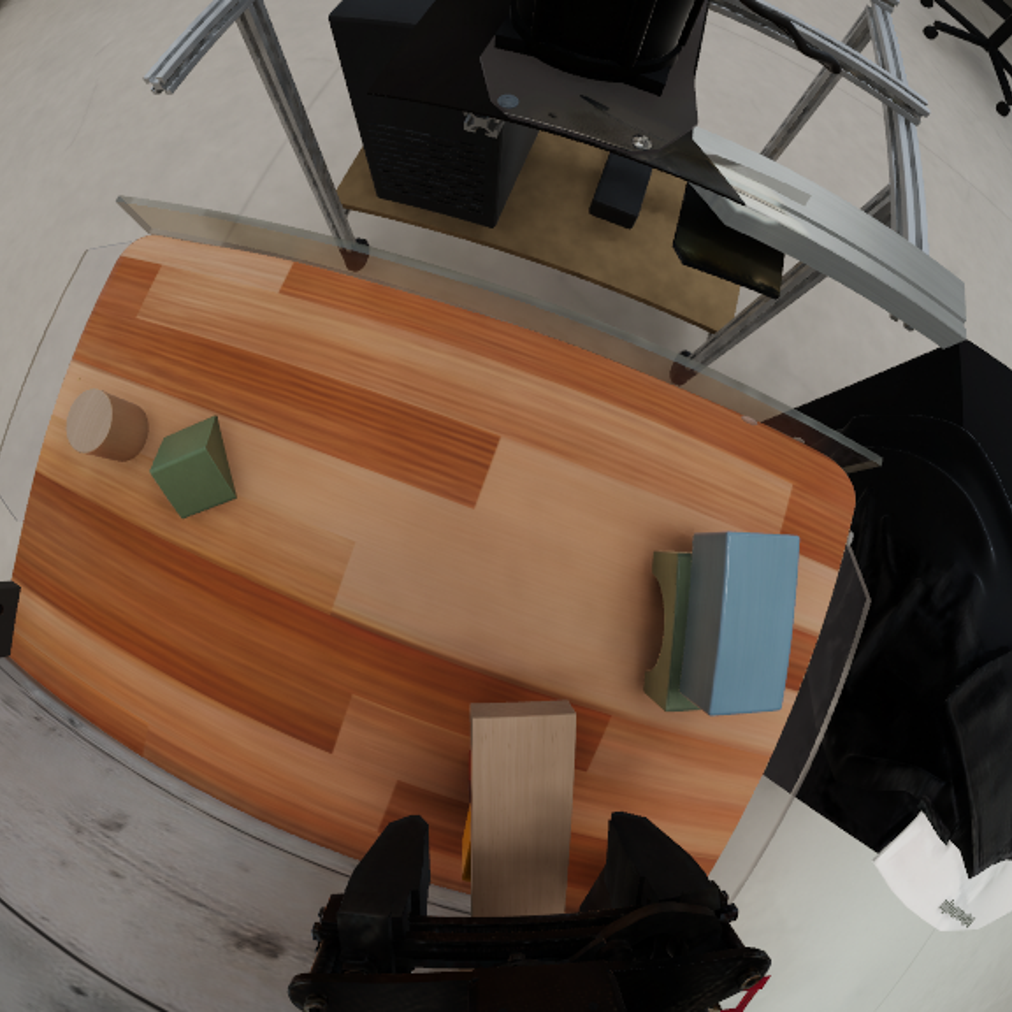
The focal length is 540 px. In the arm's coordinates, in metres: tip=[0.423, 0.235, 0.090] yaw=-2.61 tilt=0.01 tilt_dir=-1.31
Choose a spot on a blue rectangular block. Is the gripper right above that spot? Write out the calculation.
Blue rectangular block: at (724, 656)
Where the gripper would land: (515, 832)
Error right in the image ≈ 0.067 m
Error up in the image ≈ 0.056 m
Image right, in the arm's axes = (cos(yaw), sin(yaw)) = (cos(-2.61), sin(-2.61)) = (-0.862, -0.507)
Image up, in the arm's axes = (-sin(yaw), cos(yaw)) = (0.507, -0.862)
Move = error right × image right + error up × image up = 0.067 × (-0.862, -0.507) + 0.056 × (0.507, -0.862) = (-0.029, -0.082) m
New position = tip + move = (0.423, 0.235) + (-0.029, -0.082) = (0.394, 0.153) m
Length of the move = √((-0.029)² + (-0.082)²) = 0.087 m
Lined up (within 0.02 m)? 0.087 ≥ 0.02, so no
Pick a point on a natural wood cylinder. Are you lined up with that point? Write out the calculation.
Natural wood cylinder: at (88, 427)
Where the gripper would land: (515, 832)
Error right in the image ≈ -0.176 m
Error up in the image ≈ 0.138 m
Image right, in the arm's axes = (cos(yaw), sin(yaw)) = (cos(-2.61), sin(-2.61)) = (-0.862, -0.507)
Image up, in the arm's axes = (-sin(yaw), cos(yaw)) = (0.507, -0.862)
Move = error right × image right + error up × image up = -0.176 × (-0.862, -0.507) + 0.138 × (0.507, -0.862) = (0.222, -0.030) m
New position = tip + move = (0.423, 0.235) + (0.222, -0.030) = (0.645, 0.205) m
Length of the move = √(0.222² + (-0.030)²) = 0.224 m
Lined up (within 0.02 m)? 0.224 ≥ 0.02, so no
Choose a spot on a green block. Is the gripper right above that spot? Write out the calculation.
Green block: at (657, 686)
Where the gripper would land: (515, 832)
Error right in the image ≈ 0.059 m
Error up in the image ≈ 0.036 m
Image right, in the arm's axes = (cos(yaw), sin(yaw)) = (cos(-2.61), sin(-2.61)) = (-0.862, -0.507)
Image up, in the arm's axes = (-sin(yaw), cos(yaw)) = (0.507, -0.862)
Move = error right × image right + error up × image up = 0.059 × (-0.862, -0.507) + 0.036 × (0.507, -0.862) = (-0.033, -0.061) m
New position = tip + move = (0.423, 0.235) + (-0.033, -0.061) = (0.390, 0.174) m
Length of the move = √((-0.033)² + (-0.061)²) = 0.069 m
Lined up (within 0.02 m)? 0.069 ≥ 0.02, so no
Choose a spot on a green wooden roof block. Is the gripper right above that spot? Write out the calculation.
Green wooden roof block: at (206, 484)
Where the gripper would land: (515, 832)
Error right in the image ≈ -0.125 m
Error up in the image ≈ 0.115 m
Image right, in the arm's axes = (cos(yaw), sin(yaw)) = (cos(-2.61), sin(-2.61)) = (-0.862, -0.507)
Image up, in the arm's axes = (-sin(yaw), cos(yaw)) = (0.507, -0.862)
Move = error right × image right + error up × image up = -0.125 × (-0.862, -0.507) + 0.115 × (0.507, -0.862) = (0.166, -0.036) m
New position = tip + move = (0.423, 0.235) + (0.166, -0.036) = (0.589, 0.199) m
Length of the move = √(0.166² + (-0.036)²) = 0.170 m
Lined up (within 0.02 m)? 0.170 ≥ 0.02, so no
